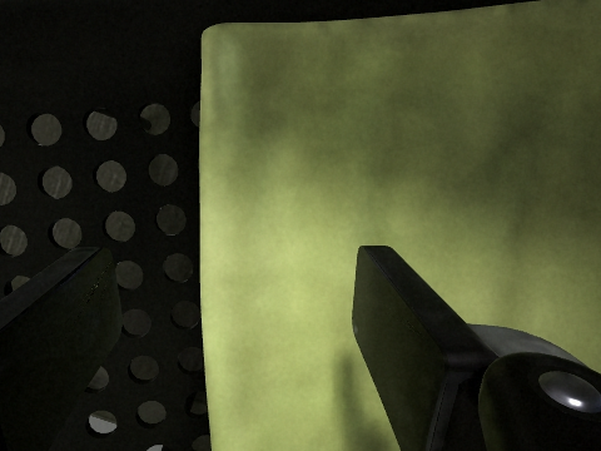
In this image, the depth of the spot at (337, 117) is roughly 13.5 cm.
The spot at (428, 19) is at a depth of 13.7 cm.
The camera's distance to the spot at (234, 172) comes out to 13.1 cm.
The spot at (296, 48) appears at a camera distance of 13.0 cm.
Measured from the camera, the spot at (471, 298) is 14.9 cm away.
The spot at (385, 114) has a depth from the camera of 13.9 cm.
